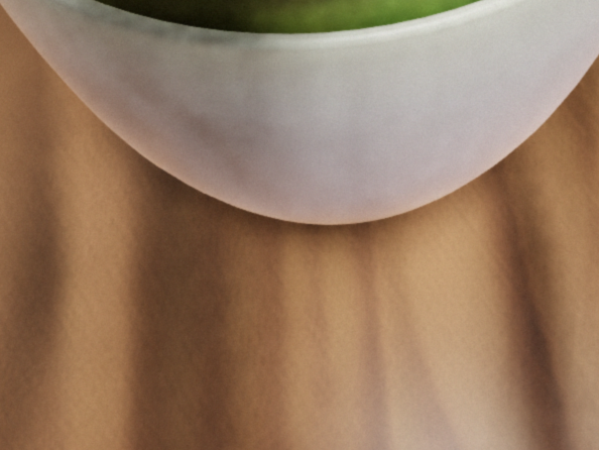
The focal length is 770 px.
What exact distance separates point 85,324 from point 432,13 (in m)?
0.10

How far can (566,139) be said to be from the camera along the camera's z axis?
0.16 m

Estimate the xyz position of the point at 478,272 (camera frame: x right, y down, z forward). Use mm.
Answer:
(35, 9, 150)

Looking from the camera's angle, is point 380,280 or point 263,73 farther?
point 380,280

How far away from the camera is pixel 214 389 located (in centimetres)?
14.7

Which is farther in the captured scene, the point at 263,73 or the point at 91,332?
the point at 91,332

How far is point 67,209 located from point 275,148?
0.285ft

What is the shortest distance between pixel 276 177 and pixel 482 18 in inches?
1.43

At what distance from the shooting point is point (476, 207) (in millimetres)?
155

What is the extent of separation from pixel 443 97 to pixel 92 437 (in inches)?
3.91

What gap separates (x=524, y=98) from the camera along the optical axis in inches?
3.55

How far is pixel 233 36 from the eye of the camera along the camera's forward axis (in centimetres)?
7.0

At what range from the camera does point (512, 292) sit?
0.15 m

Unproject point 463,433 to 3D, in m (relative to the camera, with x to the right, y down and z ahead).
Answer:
(0.030, 0.038, 0.140)

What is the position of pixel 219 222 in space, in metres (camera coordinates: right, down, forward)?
(-0.016, 0.000, 0.159)

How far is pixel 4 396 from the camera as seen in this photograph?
15.0 centimetres

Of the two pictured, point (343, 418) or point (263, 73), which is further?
point (343, 418)

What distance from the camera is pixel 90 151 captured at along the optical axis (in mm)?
167

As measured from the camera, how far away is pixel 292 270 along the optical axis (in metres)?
0.15

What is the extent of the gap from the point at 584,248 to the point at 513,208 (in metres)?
0.02

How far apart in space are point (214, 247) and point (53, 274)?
33 mm
